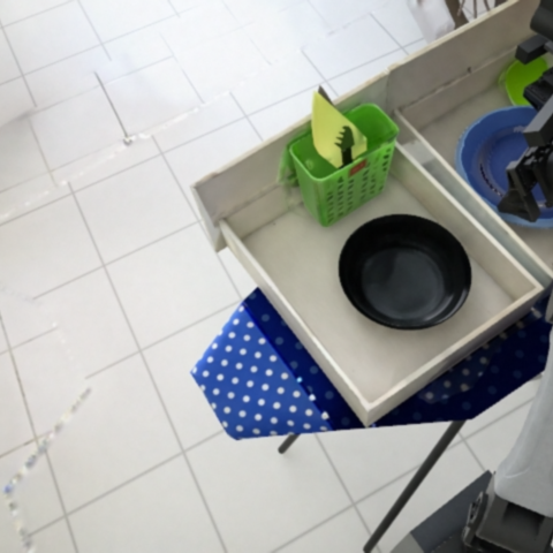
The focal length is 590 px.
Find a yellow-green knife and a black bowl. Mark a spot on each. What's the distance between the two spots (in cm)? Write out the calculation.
Yellow-green knife: pixel (332, 120), depth ~ 91.0 cm
Black bowl: pixel (424, 286), depth ~ 94.3 cm
Difference across the image ~ 29.6 cm
Depth difference = 94.3 - 91.0 = 3.3 cm
Total distance = sqrt(difference across the image**2 + depth difference**2) = sqrt(29.6**2 + 3.3**2) = 29.8 cm
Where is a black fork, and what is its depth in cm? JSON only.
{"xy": [347, 149], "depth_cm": 94.6}
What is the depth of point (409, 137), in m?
1.020
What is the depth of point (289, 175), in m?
0.976
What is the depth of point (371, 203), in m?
1.030
